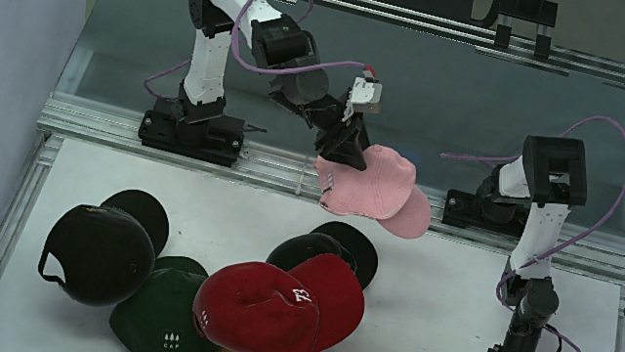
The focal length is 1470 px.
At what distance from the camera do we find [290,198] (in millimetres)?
2820

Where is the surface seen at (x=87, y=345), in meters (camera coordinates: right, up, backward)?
(-0.387, -0.292, -2.532)

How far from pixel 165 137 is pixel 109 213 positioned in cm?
38.1

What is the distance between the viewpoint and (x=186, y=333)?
8.067 ft

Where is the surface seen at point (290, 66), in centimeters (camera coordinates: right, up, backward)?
(-3.4, 17.1, -228.6)

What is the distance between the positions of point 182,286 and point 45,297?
0.917ft

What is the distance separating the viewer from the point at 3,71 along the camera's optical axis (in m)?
2.504

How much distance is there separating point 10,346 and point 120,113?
1.921 feet

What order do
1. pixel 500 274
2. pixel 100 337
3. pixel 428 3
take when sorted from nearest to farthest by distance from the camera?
pixel 100 337
pixel 500 274
pixel 428 3

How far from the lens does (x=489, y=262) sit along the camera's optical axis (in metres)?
2.788

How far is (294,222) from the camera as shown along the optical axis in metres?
2.781

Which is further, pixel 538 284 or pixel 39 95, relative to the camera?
pixel 39 95

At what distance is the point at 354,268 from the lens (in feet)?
8.604

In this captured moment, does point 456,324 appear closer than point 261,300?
No

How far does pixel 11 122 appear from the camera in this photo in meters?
2.653

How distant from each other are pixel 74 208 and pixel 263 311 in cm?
38.9

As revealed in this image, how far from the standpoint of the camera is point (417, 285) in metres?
2.726
